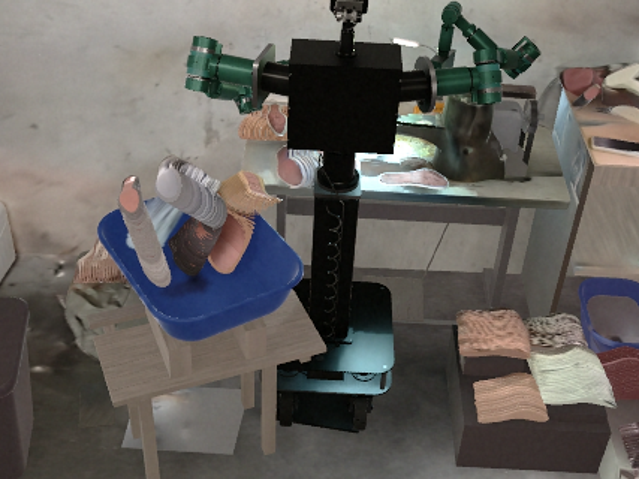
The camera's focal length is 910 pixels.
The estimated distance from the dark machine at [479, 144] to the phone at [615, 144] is 0.5 meters.
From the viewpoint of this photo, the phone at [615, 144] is 3.1 meters away.
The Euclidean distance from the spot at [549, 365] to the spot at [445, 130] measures 0.9 meters.
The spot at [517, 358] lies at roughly 3.3 meters from the camera.
